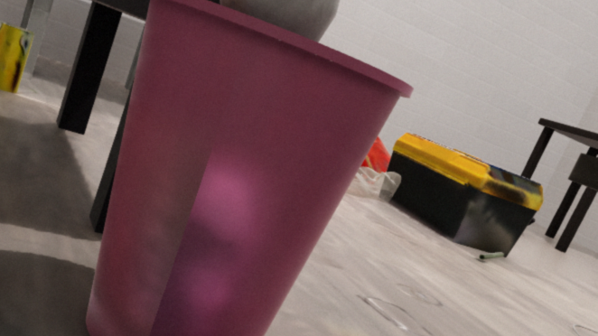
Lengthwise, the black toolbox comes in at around 39 cm.
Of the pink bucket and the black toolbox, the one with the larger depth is the black toolbox.
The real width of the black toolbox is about 20 cm.
